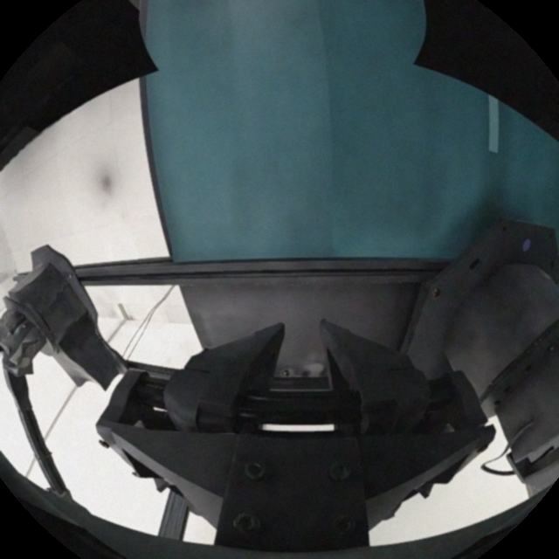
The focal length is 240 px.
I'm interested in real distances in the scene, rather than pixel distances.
dist pixel 438,376 to pixel 306,154?
about 25.8 cm
Which is the more distant of pixel 319,375 and pixel 352,37?
pixel 319,375
How far off is pixel 438,376 from whoever took this picture?
about 20.6 cm
how far pixel 251,170 from pixel 352,37
about 12.9 cm
Depth estimate for pixel 159,128, please.
about 14.0 cm
Say the depth of pixel 251,170.
about 15.6 cm
Estimate the distance between the camera and pixel 306,154.
about 14.7 cm
